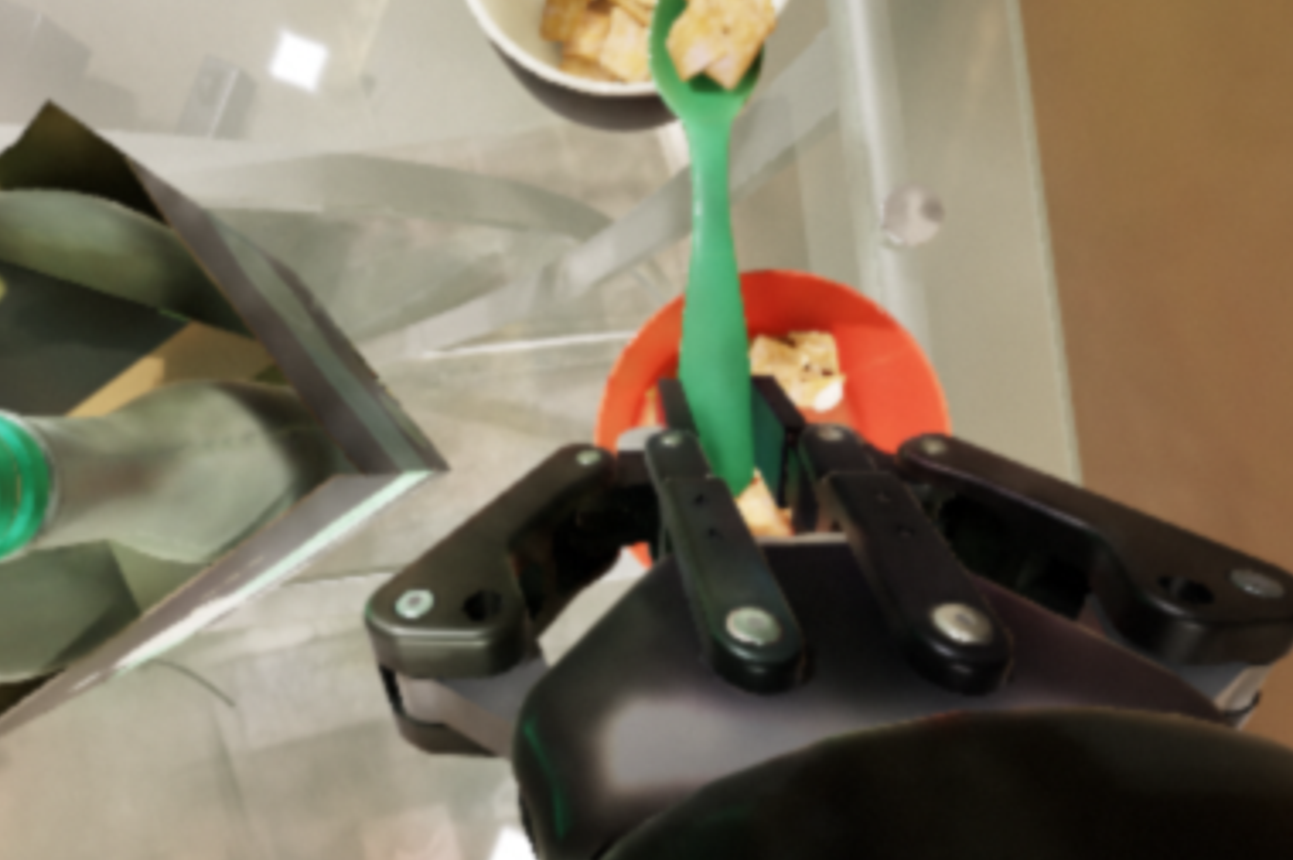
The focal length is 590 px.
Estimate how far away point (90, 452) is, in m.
0.105
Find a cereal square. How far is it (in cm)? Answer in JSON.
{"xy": [721, 18], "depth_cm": 16.1}
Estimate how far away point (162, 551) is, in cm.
13.4
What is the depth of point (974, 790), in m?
0.034
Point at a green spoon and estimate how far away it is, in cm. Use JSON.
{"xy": [704, 110], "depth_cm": 16.8}
